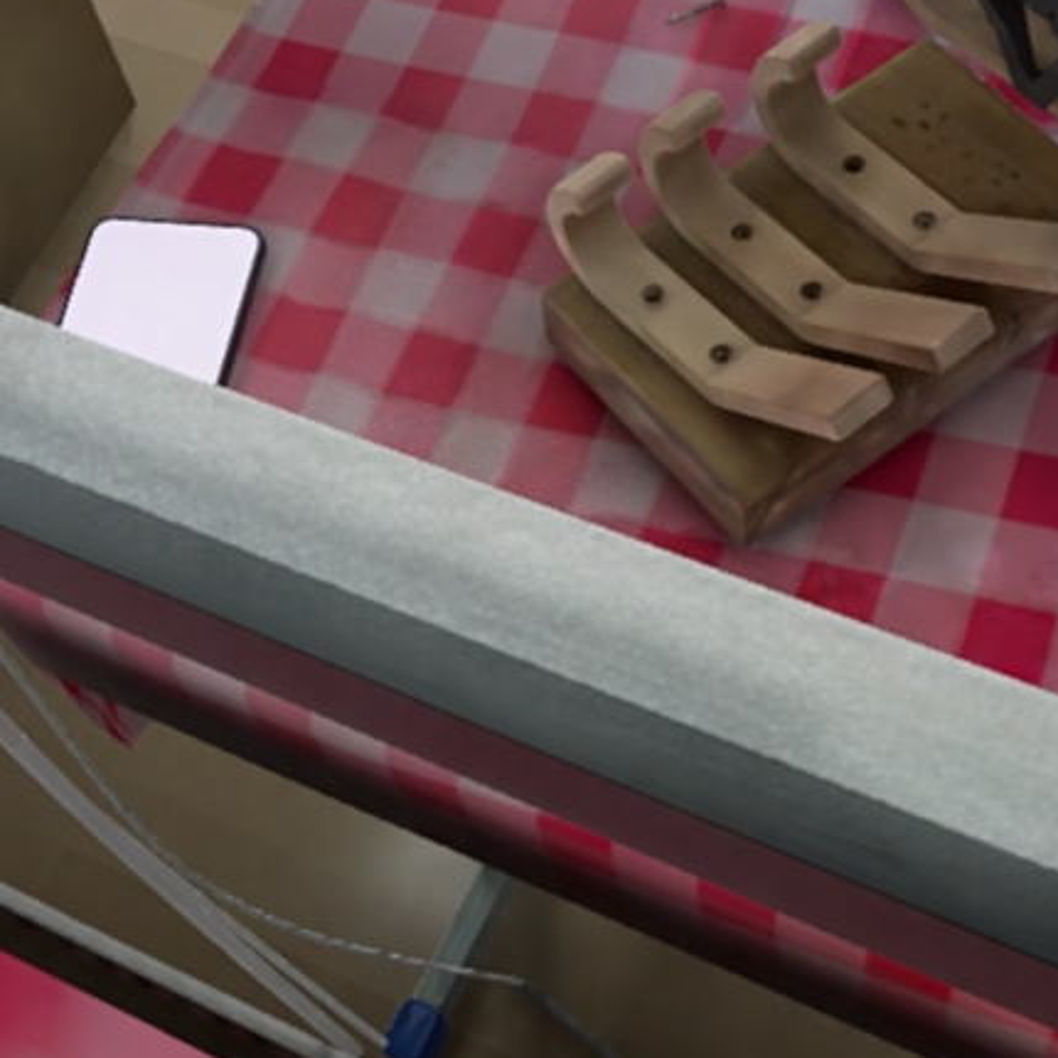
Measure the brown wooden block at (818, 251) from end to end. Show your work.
Actual size ≈ 19.3 cm
Edge pixels: (603, 400), (1021, 111)
Apparent size = √((1021 - 603)² + (400 - 111)²) = 508 px
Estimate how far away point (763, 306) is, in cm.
70.8
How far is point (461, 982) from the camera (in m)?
1.42
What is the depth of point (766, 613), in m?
0.43
